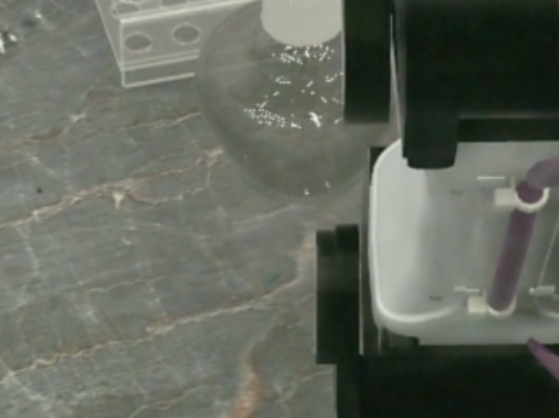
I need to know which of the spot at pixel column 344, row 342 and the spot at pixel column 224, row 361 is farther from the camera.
the spot at pixel column 224, row 361
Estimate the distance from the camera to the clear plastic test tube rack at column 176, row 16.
122.8 cm
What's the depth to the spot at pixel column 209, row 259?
118.4 cm
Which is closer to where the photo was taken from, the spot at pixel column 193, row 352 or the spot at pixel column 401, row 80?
the spot at pixel column 401, row 80
